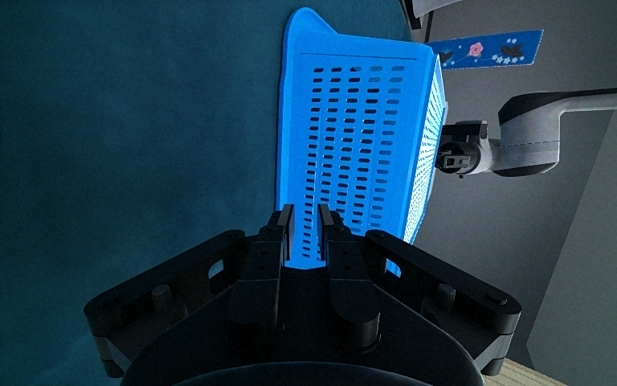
What is the distance between the spot at <312, 51> and the spot at <447, 62>, measured point to point? Report lengths in mm. Answer: 378
What is the distance between the spot at <398, 255> and the blue basket @ <403, 202>, measured point to point? Report lengths in mm. Answer: 99
What is the distance between the spot at <488, 40> and the spot at <384, 301>, measured point to point? Report lengths in mm. Answer: 513
What is the distance between the spot at <461, 367> and the spot at <337, 246>, measured point to point? Report lengths in mm. Answer: 48
is the blue basket @ <403, 202> nearer to camera compared to the spot at <447, 62>
Answer yes or no. Answer: yes
Is the spot at <461, 367> less than 100 millimeters from the camera? Answer yes or no. Answer: yes
Need depth of the spot at <384, 301> from the camera. Report lengths in mm. Answer: 69
